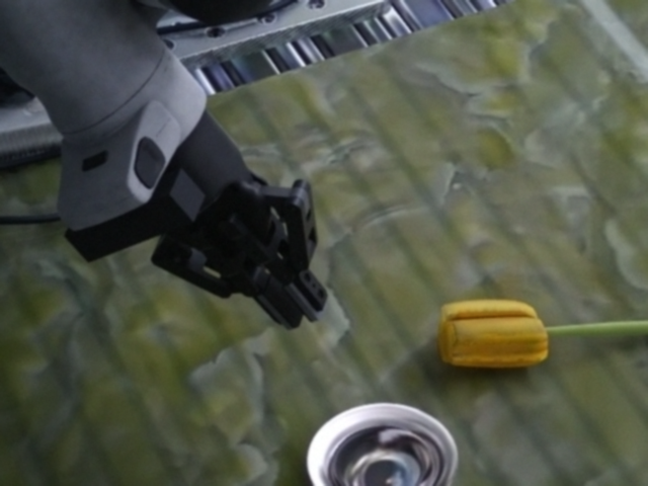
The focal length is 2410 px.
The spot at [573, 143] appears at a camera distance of 190 centimetres.
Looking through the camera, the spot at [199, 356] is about 174 centimetres away.
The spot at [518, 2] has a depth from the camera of 203 centimetres.
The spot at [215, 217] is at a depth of 158 centimetres.
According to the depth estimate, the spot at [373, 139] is 191 centimetres from the camera.
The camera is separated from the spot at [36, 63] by 148 centimetres.
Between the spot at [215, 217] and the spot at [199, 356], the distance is 19 centimetres.
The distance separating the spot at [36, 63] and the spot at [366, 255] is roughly 41 centimetres.
